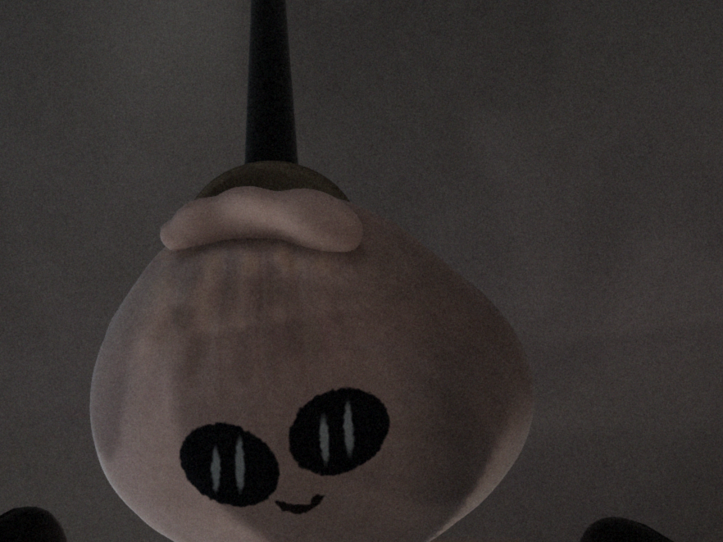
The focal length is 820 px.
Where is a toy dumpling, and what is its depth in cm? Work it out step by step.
Pixel: (317, 447)
Endpoints: (126, 296), (490, 493)
Size in the image = √((490 − 126)² + (493 − 296)²) = 414 px
Actual size ≈ 8.1 cm
Depth = focal length × actual size / size in the image = 820 × 8.1 / 414 = 16.0 cm
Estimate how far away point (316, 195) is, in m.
0.14
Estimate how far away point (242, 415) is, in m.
0.14
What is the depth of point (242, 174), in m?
0.20
